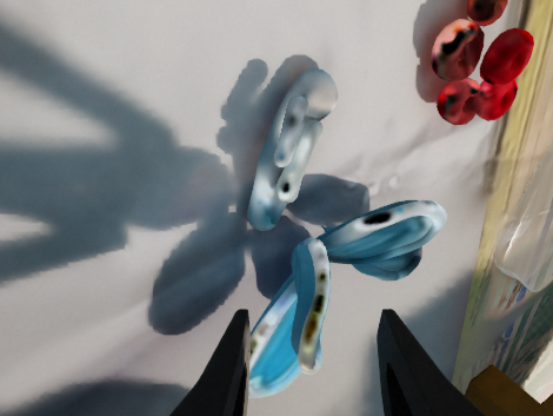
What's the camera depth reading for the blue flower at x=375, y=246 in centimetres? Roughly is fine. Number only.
15
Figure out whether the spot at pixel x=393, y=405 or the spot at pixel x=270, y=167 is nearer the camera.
spot at pixel x=393, y=405
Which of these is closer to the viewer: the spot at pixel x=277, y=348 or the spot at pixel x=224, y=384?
spot at pixel x=224, y=384
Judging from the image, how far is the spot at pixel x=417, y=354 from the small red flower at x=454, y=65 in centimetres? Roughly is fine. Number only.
10
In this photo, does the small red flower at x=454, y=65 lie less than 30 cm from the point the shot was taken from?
yep
